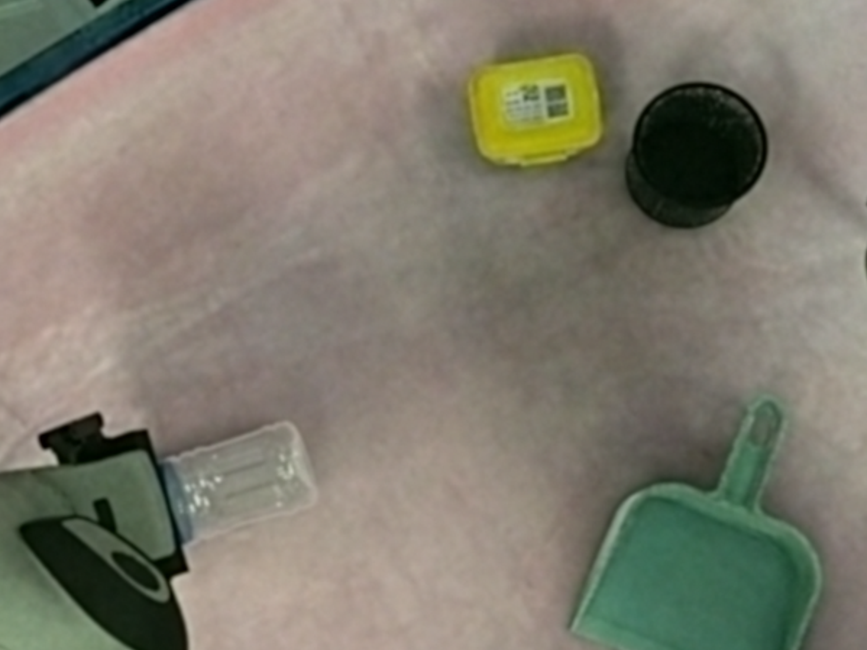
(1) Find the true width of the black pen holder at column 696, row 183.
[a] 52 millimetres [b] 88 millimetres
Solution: b
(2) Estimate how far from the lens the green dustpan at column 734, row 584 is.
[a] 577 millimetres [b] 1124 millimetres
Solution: b
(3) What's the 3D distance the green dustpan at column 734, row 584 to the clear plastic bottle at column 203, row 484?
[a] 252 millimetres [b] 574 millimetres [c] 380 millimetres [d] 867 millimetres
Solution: c
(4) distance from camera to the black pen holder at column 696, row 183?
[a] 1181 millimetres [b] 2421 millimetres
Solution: a
